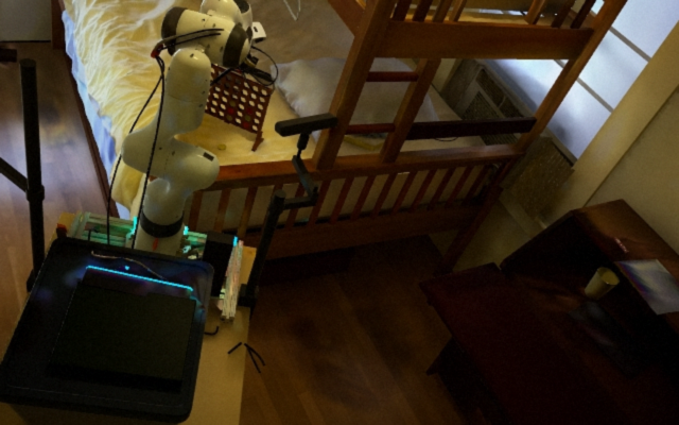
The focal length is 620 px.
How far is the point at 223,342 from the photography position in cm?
175.3

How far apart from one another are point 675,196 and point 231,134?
165.9cm

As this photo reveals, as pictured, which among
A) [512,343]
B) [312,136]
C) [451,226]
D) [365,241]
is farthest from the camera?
[451,226]

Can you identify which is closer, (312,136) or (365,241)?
(312,136)

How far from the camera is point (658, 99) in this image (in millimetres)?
2259

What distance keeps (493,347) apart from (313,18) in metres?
1.961

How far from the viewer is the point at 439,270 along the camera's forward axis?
3.289 metres

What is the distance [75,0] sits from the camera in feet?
9.374

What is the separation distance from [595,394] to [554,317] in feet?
0.990

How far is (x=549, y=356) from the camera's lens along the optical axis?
208.9 centimetres

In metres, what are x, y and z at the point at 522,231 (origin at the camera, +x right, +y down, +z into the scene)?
(0.860, 0.087, 2.930)

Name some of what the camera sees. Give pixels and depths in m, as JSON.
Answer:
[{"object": "paper cup", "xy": [608, 277], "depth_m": 2.342}, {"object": "papers", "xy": [660, 300], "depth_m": 2.045}]

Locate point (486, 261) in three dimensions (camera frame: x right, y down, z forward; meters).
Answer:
(0.746, 0.251, 3.168)

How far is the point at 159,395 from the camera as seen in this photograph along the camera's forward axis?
1.335m

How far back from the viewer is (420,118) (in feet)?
9.020

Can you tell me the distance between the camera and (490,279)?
2.268 meters

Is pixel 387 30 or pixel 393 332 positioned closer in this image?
pixel 387 30

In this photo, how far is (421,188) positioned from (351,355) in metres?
0.823
